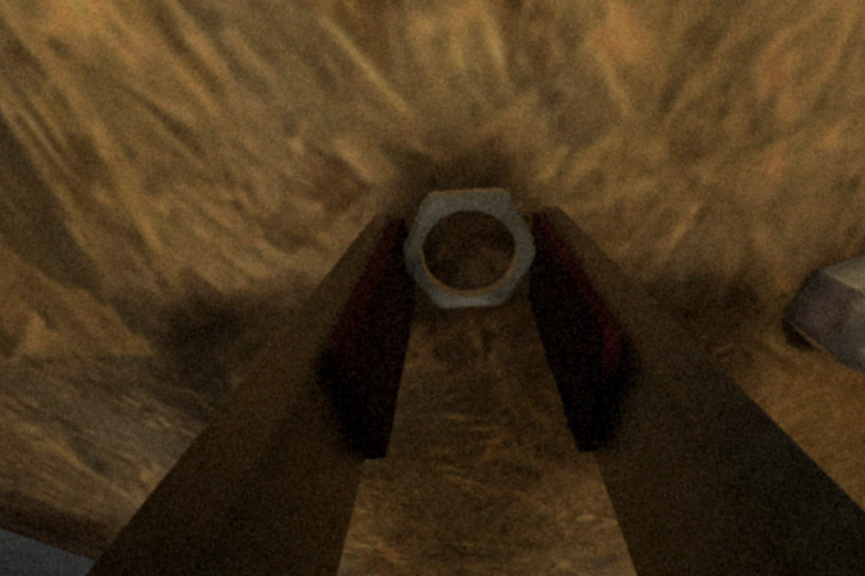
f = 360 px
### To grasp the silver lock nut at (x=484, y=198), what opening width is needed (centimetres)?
The silver lock nut at (x=484, y=198) is roughly 2.6 centimetres across.

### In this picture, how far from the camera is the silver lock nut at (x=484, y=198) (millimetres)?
Relative to the camera, the silver lock nut at (x=484, y=198) sits at a depth of 66 millimetres.

